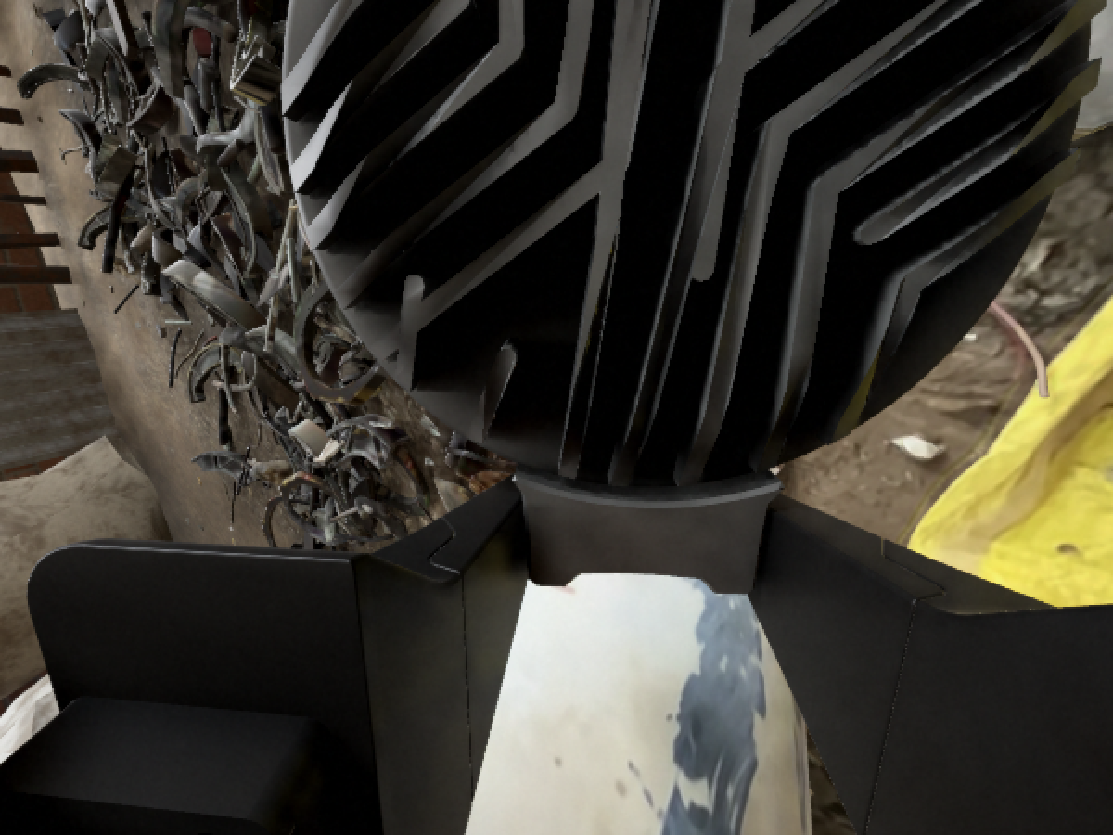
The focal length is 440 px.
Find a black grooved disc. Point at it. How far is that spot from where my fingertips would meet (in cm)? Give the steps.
Where the fingertips would meet: pixel (619, 496), depth ≈ 10.5 cm
Black grooved disc: pixel (646, 114), depth ≈ 6.9 cm
Ahead = object depth − fingertip depth = 6.9 − 10.5 = -3.6 cm
Right of the fingertips ≈ -0.2 cm
Down from the fingertips ≈ -6.9 cm
Straight-line distance = √(ahead² + right² + down²) = √((-3.6)² + (-0.2)² + (-6.9)²) = 7.8 cm
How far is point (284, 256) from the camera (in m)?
0.521
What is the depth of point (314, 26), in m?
0.069
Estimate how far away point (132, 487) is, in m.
1.373
